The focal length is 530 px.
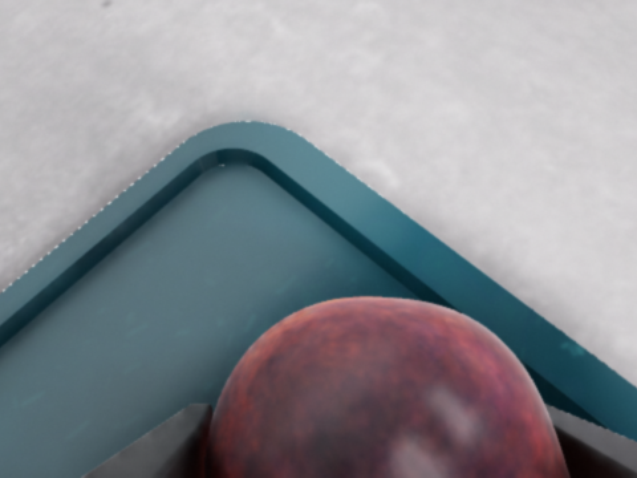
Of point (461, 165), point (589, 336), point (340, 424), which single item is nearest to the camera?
point (340, 424)

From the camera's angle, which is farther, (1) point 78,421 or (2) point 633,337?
(2) point 633,337

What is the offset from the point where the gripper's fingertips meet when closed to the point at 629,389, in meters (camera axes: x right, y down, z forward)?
(0.069, -0.001, 0.029)

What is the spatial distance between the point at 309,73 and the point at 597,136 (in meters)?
0.099

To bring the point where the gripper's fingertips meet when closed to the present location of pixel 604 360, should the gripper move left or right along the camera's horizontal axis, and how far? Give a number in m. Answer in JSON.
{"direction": "right", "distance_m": 0.071}

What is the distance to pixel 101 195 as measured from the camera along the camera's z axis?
16.6 centimetres

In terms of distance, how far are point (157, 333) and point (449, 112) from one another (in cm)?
12.0

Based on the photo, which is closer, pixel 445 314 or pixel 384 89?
pixel 445 314

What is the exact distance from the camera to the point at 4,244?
0.157m

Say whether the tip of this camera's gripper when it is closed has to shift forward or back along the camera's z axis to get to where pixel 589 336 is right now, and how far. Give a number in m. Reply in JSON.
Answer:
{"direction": "forward", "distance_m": 0.047}

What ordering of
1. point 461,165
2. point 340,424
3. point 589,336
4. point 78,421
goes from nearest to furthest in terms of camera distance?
point 340,424
point 78,421
point 589,336
point 461,165

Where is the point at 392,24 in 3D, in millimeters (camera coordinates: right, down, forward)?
(27, -81, 201)

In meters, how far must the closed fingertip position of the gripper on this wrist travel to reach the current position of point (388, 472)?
0.043

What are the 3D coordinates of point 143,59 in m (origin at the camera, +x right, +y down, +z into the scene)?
(-0.064, -0.066, 0.190)

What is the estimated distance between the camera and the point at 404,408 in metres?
0.066

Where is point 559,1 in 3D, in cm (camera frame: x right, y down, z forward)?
(9.2, -9.1, 20.9)

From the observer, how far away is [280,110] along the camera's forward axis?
0.598 ft

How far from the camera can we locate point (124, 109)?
0.592 ft

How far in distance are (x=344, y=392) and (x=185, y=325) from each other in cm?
8.4

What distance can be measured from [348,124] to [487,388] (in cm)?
12.6

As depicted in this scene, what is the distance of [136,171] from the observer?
0.557 feet

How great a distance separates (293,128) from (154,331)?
0.269ft

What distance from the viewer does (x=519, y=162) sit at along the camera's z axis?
0.177 m

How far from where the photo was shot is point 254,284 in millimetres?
148

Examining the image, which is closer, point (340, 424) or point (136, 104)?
point (340, 424)

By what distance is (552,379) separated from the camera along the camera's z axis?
0.444 ft
